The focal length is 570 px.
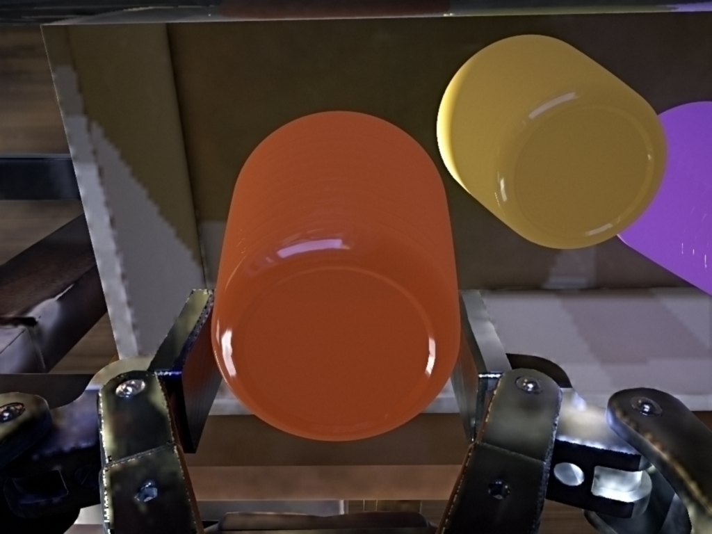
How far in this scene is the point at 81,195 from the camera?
0.610 feet

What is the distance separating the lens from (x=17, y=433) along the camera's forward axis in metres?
0.093

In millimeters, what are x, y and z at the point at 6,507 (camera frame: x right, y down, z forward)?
(-66, 45, 106)

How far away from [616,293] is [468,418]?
202 mm

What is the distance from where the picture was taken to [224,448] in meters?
0.211

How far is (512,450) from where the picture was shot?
89mm

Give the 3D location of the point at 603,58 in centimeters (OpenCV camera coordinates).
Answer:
(10.9, -9.2, 24.9)

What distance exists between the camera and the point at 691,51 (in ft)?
0.810

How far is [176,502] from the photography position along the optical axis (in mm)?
76

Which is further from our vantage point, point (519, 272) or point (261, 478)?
point (519, 272)

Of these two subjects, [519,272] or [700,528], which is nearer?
[700,528]

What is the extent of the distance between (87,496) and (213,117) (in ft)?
0.638

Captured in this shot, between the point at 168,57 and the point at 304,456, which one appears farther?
the point at 168,57

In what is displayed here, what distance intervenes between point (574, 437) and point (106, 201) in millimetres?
158

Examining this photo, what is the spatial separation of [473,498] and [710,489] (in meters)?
0.036

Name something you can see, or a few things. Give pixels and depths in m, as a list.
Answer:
- orange cup (316, 236): 0.117 m

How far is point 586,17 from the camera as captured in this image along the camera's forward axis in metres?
0.242

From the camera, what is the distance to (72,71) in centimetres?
17.0
